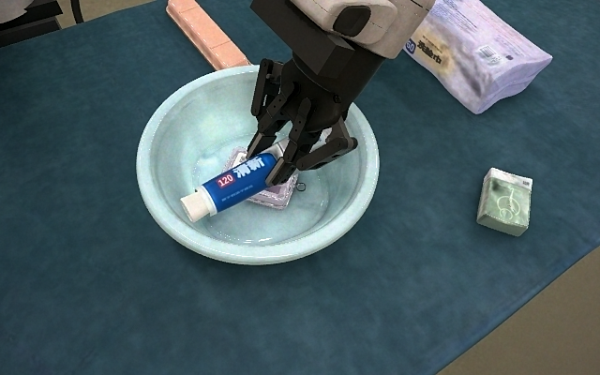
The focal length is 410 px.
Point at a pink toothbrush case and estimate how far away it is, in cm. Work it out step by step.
Pixel: (182, 11)
Endpoints: (195, 44), (216, 25)
Apparent span = √((216 − 195)² + (44 − 25)²) = 28 px
Real span ≈ 4.4 cm
Depth = focal length × real span / apparent span = 410 × 4.4 / 28 = 64.4 cm
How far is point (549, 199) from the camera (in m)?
0.531
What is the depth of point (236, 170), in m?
0.427
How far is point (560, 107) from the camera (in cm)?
61.9
